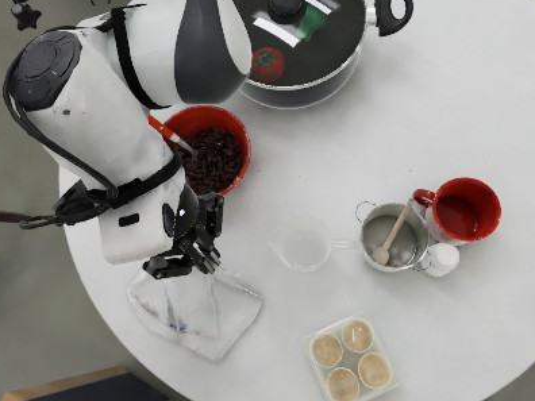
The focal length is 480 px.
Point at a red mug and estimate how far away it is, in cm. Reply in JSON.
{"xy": [472, 215], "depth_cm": 74.0}
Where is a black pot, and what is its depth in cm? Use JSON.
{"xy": [297, 95], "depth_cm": 74.2}
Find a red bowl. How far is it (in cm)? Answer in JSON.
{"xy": [185, 123], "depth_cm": 80.1}
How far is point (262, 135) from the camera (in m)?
0.817
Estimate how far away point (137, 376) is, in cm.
145.2
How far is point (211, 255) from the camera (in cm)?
61.4
